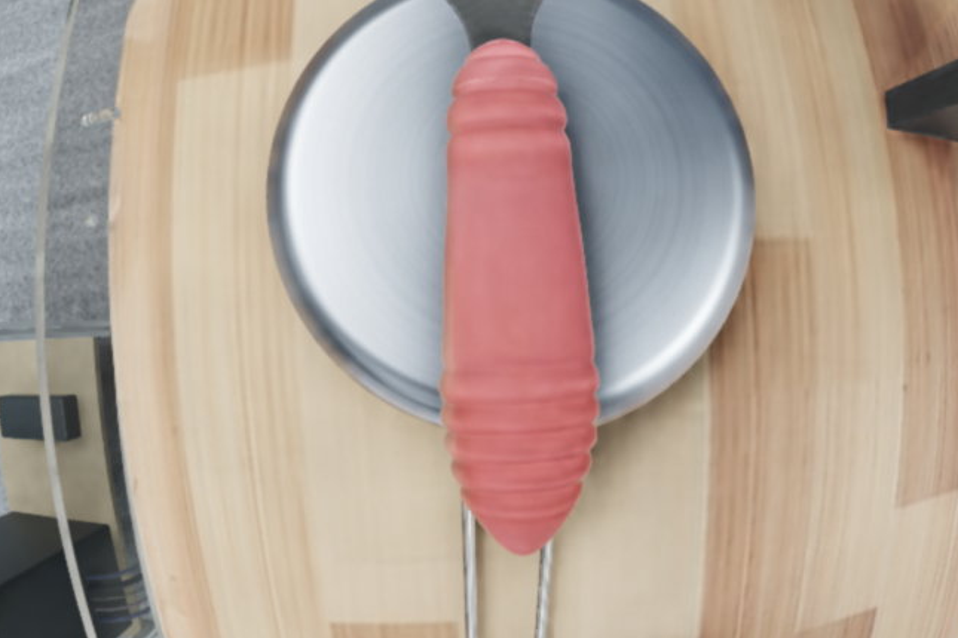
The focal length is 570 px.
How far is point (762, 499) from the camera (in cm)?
12.1
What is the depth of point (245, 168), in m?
0.12
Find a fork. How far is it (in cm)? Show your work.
Position in the image: (504, 109)
Opposite edges: (447, 198), (574, 193)
Size in pixels = sqrt((574 - 447)^2 + (198 - 193)^2) = 127 px
Actual size: about 1.8 cm
Depth = focal length * actual size / size in pixels = 570 * 1.8 / 127 = 8.1 cm
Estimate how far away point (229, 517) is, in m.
0.12
